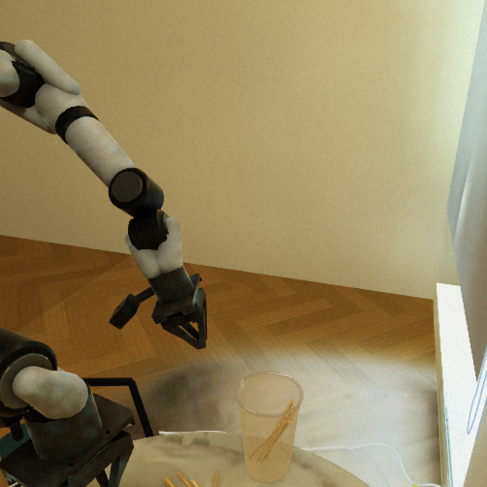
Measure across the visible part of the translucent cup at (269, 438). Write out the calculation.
Actual size ≈ 17.8 cm
Endpoints: (269, 370), (269, 482)
Apparent size = 482 - 370 = 112 px
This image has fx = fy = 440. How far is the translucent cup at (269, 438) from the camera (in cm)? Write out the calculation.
Depth = focal length × actual size / apparent size = 440 × 17.8 / 112 = 69.9 cm
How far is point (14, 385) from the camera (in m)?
0.322
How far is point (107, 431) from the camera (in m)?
0.414
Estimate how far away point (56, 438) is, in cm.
37.5
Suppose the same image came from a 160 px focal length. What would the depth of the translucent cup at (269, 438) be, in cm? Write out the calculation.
Depth = focal length × actual size / apparent size = 160 × 17.8 / 112 = 25.4 cm
